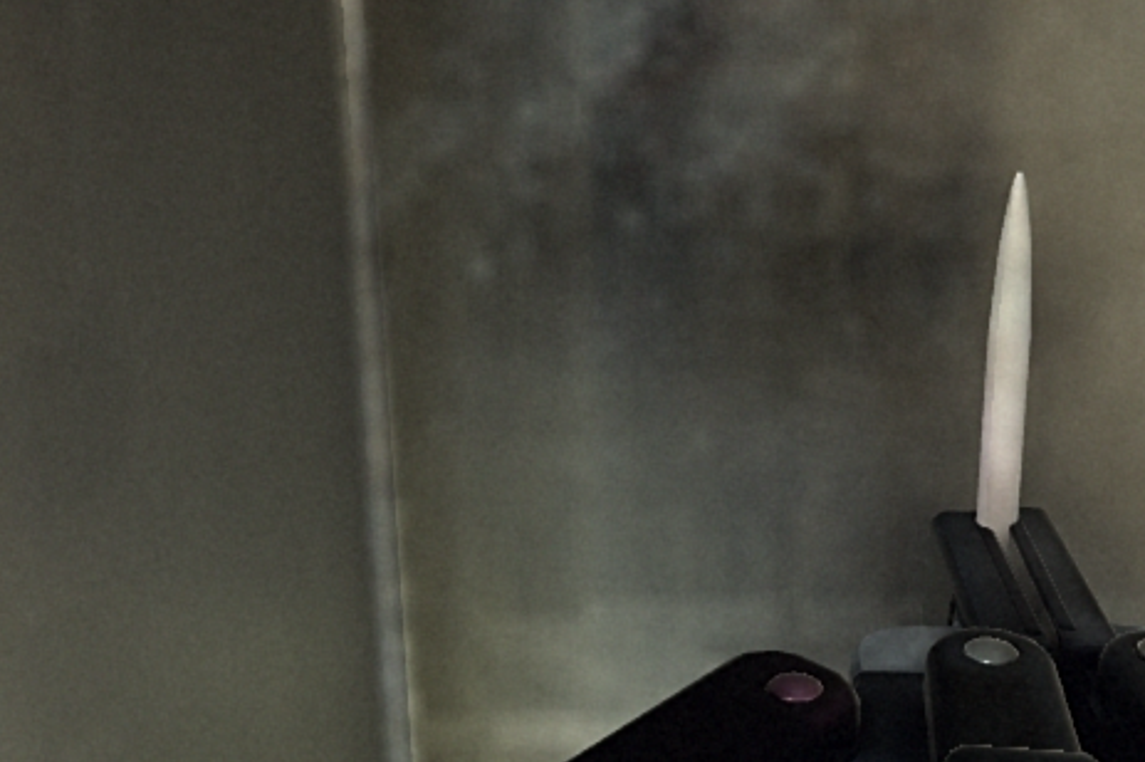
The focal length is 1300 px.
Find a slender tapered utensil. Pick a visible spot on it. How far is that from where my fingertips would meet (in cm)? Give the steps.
Where the fingertips would meet: at (979, 576), depth ≈ 16.7 cm
Slender tapered utensil: at (1002, 434), depth ≈ 15.3 cm
Ahead = object depth - fingertip depth = 15.3 - 16.7 = -1.4 cm
Right of the fingertips ≈ -0.1 cm
Down from the fingertips ≈ -1.8 cm
Distance = √(ahead² + right² + down²) = √((-1.4)² + (-0.1)² + (-1.8)²) = 2.3 cm
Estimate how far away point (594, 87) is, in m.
0.199
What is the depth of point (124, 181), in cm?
12.8
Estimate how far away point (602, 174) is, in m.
0.204
